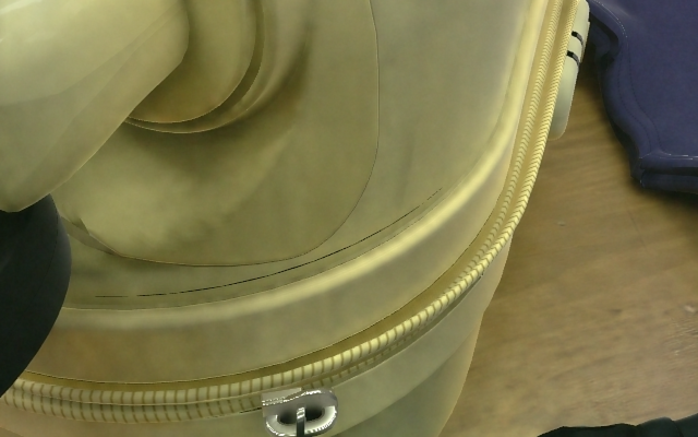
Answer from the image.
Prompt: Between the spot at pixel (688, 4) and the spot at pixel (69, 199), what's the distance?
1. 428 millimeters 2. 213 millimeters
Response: 1.

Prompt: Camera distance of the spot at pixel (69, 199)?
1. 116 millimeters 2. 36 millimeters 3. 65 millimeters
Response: 1.

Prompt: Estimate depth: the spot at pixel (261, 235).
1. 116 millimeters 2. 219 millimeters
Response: 1.

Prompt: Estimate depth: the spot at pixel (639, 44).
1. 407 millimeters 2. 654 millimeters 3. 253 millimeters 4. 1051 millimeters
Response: 1.

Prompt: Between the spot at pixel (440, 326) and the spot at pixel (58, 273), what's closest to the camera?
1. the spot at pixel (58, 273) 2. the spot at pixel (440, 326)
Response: 1.

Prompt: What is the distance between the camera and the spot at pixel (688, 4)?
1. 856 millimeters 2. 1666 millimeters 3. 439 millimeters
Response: 3.

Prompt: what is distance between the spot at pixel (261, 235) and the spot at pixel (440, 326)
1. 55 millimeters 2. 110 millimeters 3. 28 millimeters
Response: 1.

